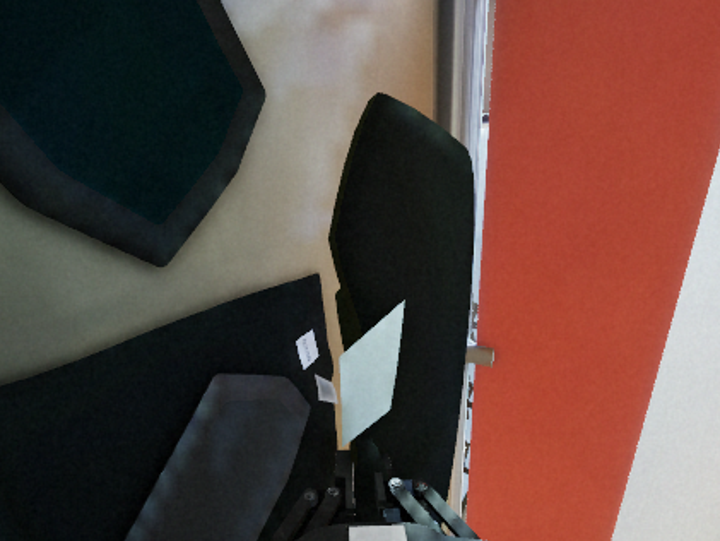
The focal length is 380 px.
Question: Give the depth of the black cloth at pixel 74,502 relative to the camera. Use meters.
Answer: Maybe 0.216 m.

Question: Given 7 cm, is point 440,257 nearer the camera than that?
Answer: Nope.

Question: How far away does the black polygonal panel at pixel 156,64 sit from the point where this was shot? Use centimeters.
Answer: It's 25.5 cm away.

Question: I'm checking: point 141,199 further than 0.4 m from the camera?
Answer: Nope.

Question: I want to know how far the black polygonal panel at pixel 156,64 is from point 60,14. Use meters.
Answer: Just about 0.053 m.

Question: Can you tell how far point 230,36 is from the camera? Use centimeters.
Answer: 30.5 cm from the camera.

